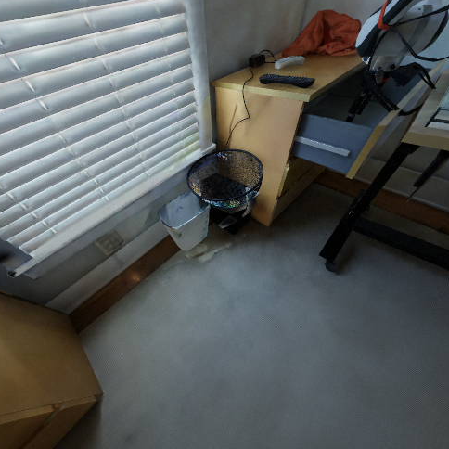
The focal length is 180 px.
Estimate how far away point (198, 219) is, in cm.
100.9
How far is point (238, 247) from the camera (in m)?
1.168
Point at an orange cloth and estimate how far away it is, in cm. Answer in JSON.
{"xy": [339, 27], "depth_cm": 89.6}
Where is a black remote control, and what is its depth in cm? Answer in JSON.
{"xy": [267, 78], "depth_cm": 73.9}
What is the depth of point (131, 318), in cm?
97.2
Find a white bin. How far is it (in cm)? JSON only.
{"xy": [173, 216], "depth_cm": 114.0}
